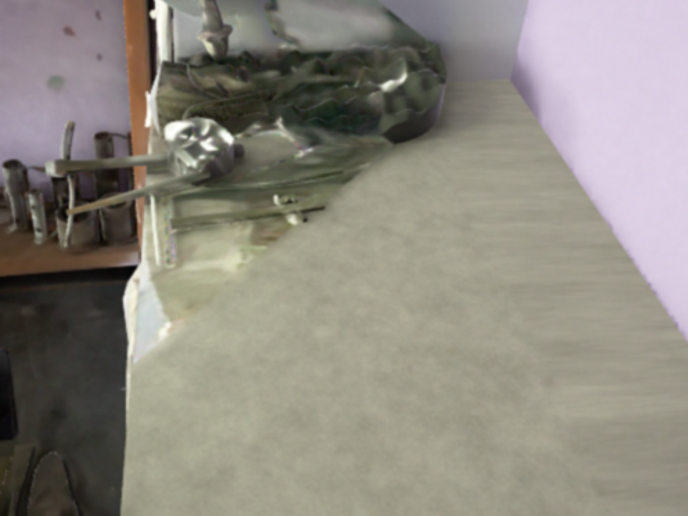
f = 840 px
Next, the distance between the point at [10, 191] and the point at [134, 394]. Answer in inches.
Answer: 23.4
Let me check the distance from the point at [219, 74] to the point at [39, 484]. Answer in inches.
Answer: 17.8
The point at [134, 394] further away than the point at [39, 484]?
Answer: no
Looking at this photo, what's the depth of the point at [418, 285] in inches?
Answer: 23.4
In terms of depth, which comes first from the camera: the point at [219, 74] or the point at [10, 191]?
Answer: point at [219, 74]
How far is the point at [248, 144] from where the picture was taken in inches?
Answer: 28.6
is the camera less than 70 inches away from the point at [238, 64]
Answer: yes
